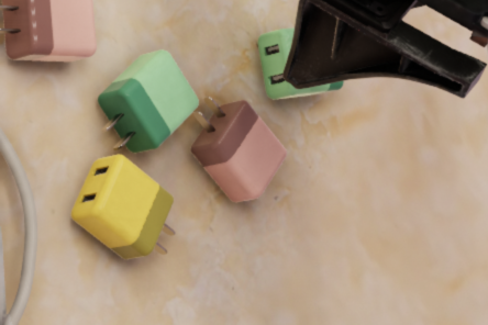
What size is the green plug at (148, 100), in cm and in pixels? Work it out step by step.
Actual size ~ 5.2 cm
Opposite edges: (116, 132), (181, 70)
Apparent size = sqrt((181 - 116)**2 + (132 - 70)**2) = 90 px
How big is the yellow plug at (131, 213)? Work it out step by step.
Actual size ~ 5.2 cm
Opposite edges: (85, 178), (159, 235)
Apparent size = sqrt((159 - 85)**2 + (235 - 178)**2) = 93 px
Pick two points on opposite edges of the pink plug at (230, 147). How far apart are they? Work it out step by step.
Actual size ~ 4.5 cm
Opposite edges: (205, 169), (263, 120)
Apparent size = sqrt((263 - 205)**2 + (169 - 120)**2) = 76 px
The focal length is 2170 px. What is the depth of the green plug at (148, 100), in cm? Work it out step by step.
Depth = focal length * actual size / apparent size = 2170 * 5.2 / 90 = 125.4 cm
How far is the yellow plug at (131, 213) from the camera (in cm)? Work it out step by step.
Depth = focal length * actual size / apparent size = 2170 * 5.2 / 93 = 121.3 cm
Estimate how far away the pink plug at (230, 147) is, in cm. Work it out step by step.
Depth = focal length * actual size / apparent size = 2170 * 4.5 / 76 = 128.5 cm
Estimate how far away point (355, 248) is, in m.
1.364
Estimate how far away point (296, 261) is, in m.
1.325
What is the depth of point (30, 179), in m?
1.193
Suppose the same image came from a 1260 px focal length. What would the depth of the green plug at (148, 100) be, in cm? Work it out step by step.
Depth = focal length * actual size / apparent size = 1260 * 5.2 / 90 = 72.8 cm
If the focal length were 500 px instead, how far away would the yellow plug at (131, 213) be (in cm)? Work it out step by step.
Depth = focal length * actual size / apparent size = 500 * 5.2 / 93 = 28.0 cm
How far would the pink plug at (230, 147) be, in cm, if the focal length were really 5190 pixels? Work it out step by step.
Depth = focal length * actual size / apparent size = 5190 * 4.5 / 76 = 307.3 cm
